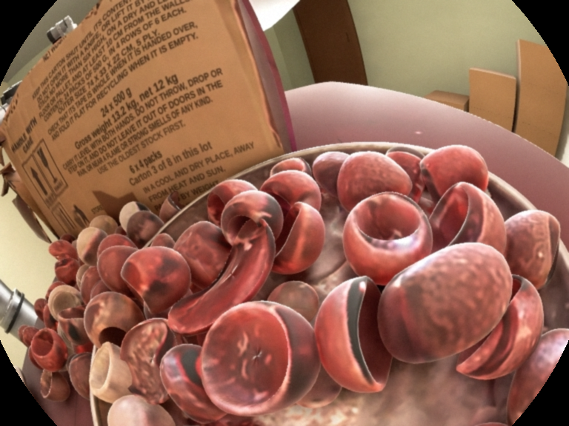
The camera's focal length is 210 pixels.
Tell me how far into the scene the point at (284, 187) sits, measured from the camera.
11.3 cm
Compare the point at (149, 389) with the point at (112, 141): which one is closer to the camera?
The point at (149, 389)
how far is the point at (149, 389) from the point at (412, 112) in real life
38.4 cm
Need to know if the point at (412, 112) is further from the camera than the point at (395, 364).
Yes
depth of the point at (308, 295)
8.5 cm
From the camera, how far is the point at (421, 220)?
7.1 cm
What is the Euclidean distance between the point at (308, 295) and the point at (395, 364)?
4.8 cm
